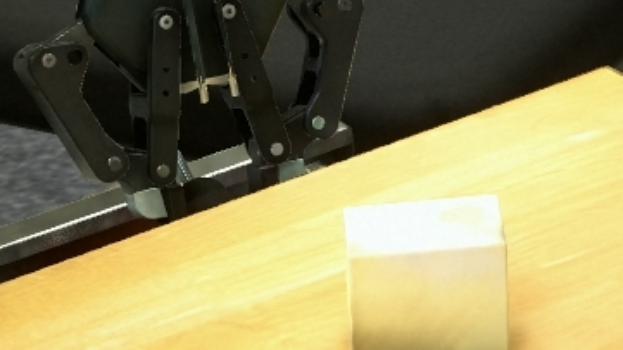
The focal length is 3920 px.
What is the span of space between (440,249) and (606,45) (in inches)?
46.90

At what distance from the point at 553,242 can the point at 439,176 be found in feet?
0.229

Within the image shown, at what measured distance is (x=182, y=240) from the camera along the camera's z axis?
1.431 meters

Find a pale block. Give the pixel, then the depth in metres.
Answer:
(458, 254), 1.313 metres

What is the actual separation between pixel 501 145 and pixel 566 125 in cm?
2.9

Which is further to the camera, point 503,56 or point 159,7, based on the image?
point 503,56

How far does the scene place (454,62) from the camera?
2.390 metres

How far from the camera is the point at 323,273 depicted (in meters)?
1.401

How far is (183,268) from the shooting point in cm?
141.1

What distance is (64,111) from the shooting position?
1.491 metres

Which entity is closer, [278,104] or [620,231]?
[620,231]

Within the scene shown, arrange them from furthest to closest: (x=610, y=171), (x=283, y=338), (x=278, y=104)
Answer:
1. (x=278, y=104)
2. (x=610, y=171)
3. (x=283, y=338)

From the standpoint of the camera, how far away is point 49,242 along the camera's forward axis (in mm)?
1588

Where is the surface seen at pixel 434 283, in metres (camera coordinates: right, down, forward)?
(0.041, 0.037, 1.318)

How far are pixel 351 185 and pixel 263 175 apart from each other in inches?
2.59

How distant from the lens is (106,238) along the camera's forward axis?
5.319 ft

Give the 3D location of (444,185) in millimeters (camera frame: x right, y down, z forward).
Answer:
(49, 4, 1457)

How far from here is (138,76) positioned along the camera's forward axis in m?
1.504
